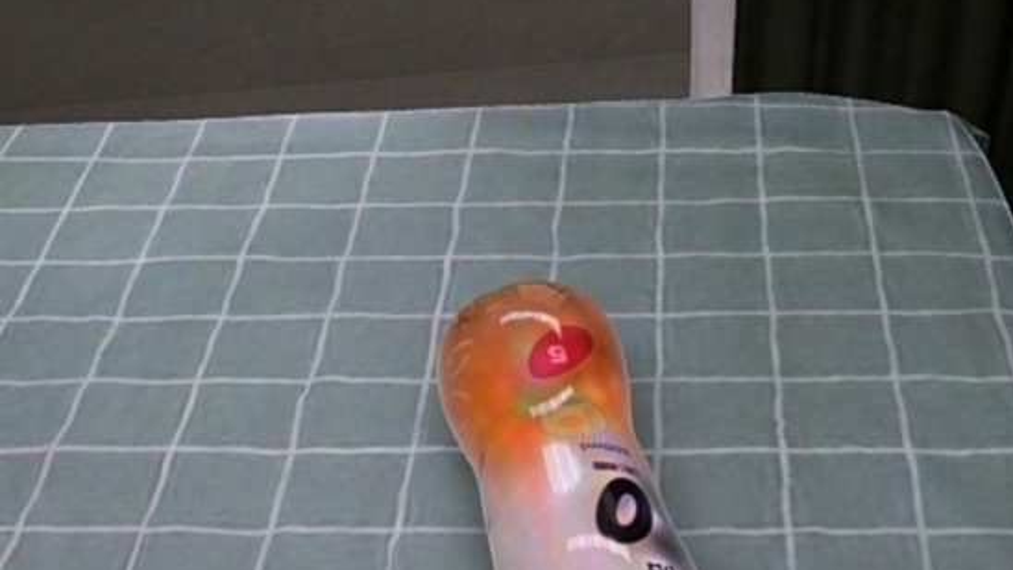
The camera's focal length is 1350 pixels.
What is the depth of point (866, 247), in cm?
60.4
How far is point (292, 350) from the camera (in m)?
0.572
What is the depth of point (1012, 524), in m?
0.485
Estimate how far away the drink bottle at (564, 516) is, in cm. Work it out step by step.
Actual size ≈ 5.8 cm
Endpoints: (488, 536), (659, 492)
Apparent size = sqrt((659 - 488)^2 + (536 - 492)^2) = 177 px
Depth = focal length * actual size / apparent size = 1350 * 5.8 / 177 = 44.2 cm
